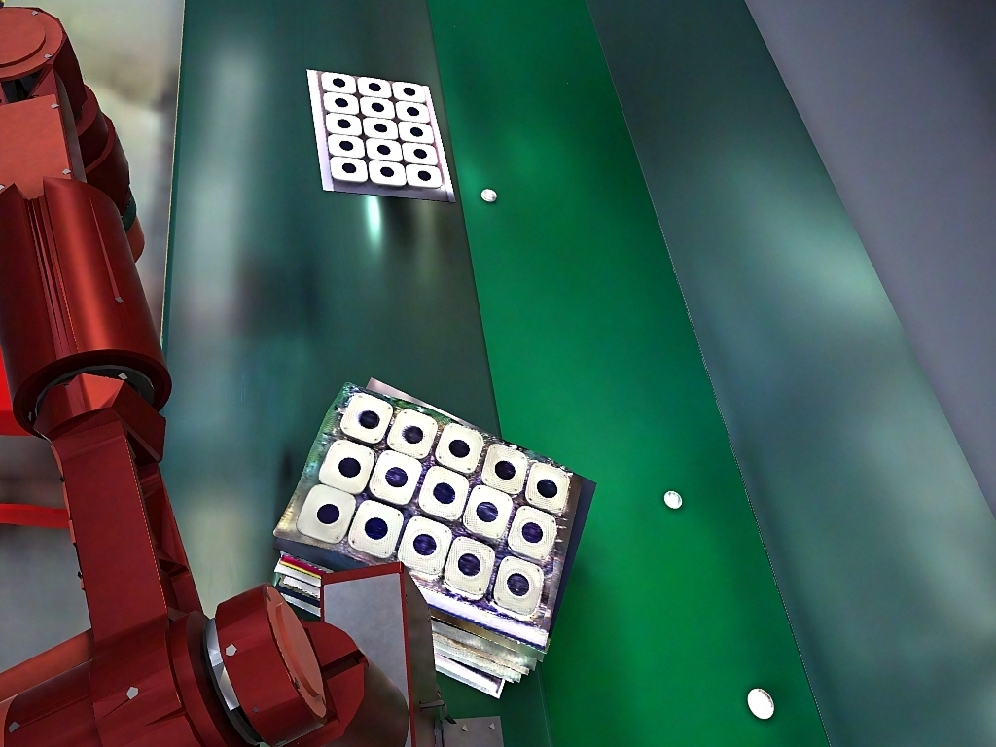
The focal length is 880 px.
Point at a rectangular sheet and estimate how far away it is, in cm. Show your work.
Location: (389, 476)
Edges: (306, 461), (564, 559)
Size in the image = √((564 - 306)² + (559 - 461)²) = 276 px
Physical size ≈ 22.9 cm
Distance = focal length × physical size / size in the image = 880 × 22.9 / 276 = 73.0 cm
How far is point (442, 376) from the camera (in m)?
0.977
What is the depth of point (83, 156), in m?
0.492
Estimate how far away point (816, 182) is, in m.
1.406
